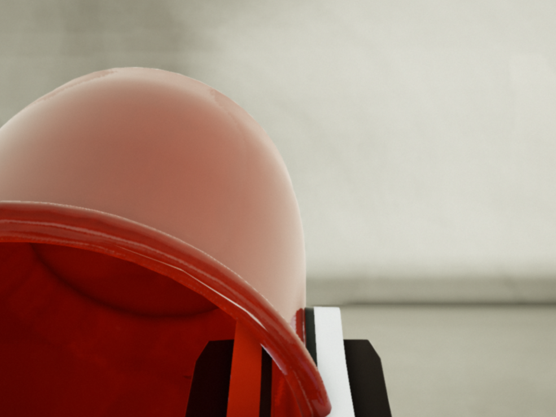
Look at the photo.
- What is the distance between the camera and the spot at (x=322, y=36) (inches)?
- ~9.2 in
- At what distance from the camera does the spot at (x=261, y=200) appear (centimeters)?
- ~12.8 cm
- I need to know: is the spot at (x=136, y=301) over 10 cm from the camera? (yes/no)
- yes
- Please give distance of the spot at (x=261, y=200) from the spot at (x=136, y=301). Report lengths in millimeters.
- ~78 mm
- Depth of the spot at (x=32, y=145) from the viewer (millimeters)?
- ~114 mm
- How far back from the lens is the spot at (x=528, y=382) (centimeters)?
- ~25.0 cm
